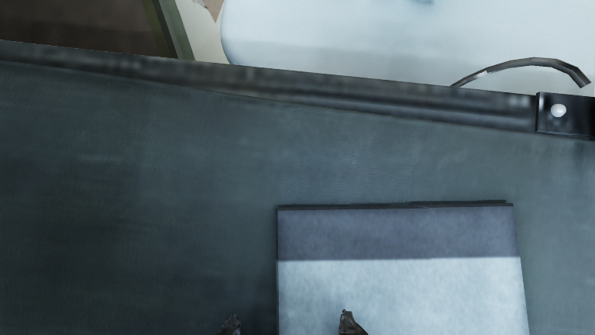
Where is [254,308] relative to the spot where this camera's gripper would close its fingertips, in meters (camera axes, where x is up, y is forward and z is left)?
(-0.007, 0.019, 0.017)

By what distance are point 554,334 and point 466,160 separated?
0.090m

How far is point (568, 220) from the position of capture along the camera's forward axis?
12.8 cm

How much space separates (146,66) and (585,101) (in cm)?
21.6

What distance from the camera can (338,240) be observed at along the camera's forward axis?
0.124 metres

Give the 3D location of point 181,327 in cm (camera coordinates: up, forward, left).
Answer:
(-7.6, 12.7, 5.5)

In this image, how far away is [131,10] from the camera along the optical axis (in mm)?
302

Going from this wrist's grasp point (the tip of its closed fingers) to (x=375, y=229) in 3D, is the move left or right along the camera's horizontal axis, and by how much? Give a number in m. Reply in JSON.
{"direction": "right", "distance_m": 0.039}

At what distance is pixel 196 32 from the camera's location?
1.345ft

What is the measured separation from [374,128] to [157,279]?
0.417 feet

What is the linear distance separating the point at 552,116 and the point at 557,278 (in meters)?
0.077

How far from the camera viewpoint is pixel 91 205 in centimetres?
13.1

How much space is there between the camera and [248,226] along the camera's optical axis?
12.9cm

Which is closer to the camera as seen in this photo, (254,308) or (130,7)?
(254,308)

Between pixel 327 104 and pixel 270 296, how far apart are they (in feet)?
0.317

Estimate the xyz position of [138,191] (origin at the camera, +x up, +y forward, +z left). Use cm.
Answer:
(-1.2, 13.1, 7.7)

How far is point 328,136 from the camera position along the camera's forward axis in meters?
0.131

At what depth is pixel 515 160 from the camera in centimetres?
13.0

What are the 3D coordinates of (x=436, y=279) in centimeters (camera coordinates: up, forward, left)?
(-5.1, 12.2, -6.3)

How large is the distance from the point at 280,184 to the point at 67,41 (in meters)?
0.336

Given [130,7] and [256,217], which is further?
[130,7]

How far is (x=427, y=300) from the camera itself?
0.399 feet

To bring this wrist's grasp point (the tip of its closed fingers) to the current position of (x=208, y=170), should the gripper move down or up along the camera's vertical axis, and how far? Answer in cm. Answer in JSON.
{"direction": "up", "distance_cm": 5.8}

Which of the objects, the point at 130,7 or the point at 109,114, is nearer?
the point at 109,114

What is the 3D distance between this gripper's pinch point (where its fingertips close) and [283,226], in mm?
37
